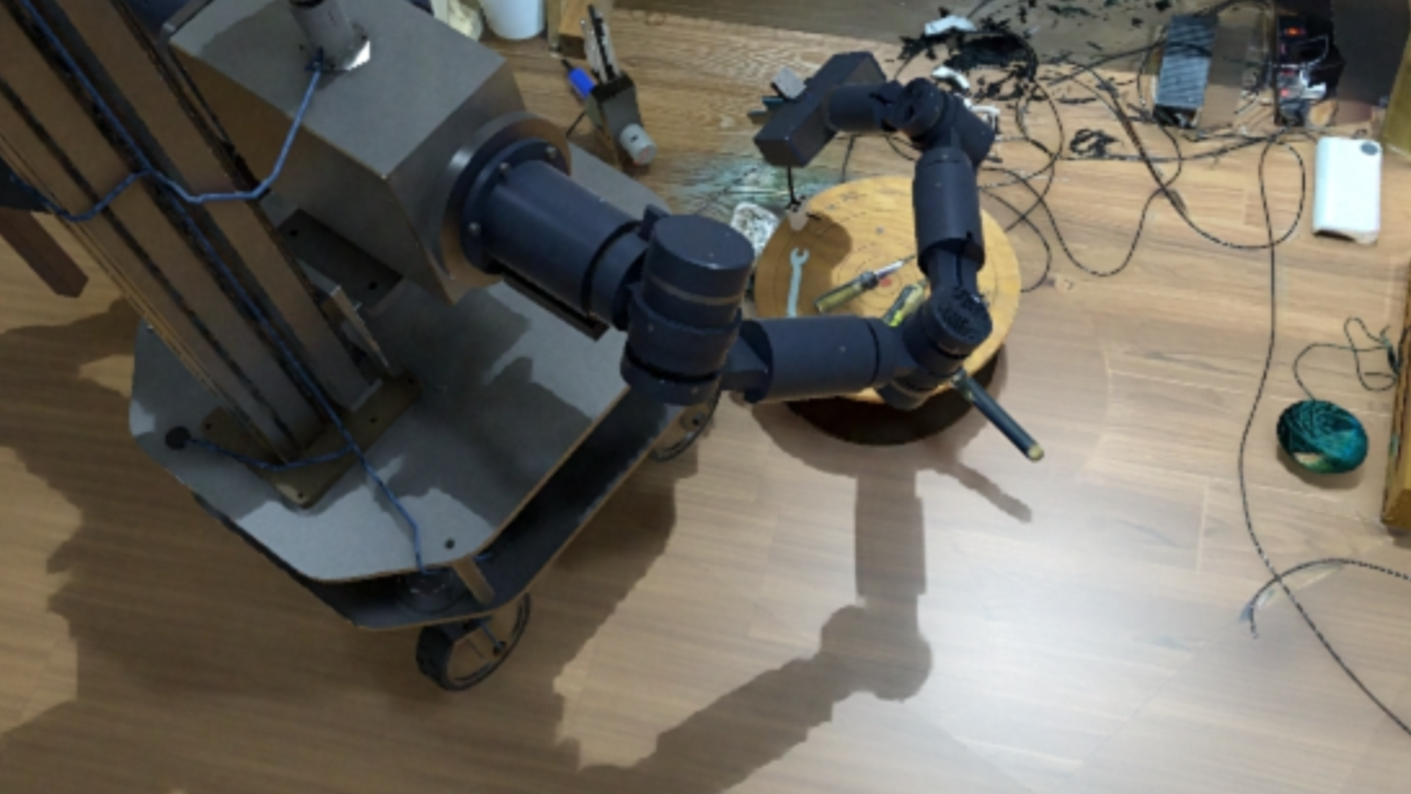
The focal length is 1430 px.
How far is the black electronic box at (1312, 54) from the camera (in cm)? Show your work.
True span ≈ 10.9 cm
Edge pixels: (1271, 56), (1340, 54)
Span in pixels = √((1340 − 1271)² + (56 − 54)²) = 69 px
Depth = focal length × true span / span in pixels = 1430 × 10.9 / 69 = 225.9 cm
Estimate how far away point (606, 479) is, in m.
1.690
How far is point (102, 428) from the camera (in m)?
2.082
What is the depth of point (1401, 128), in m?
2.113
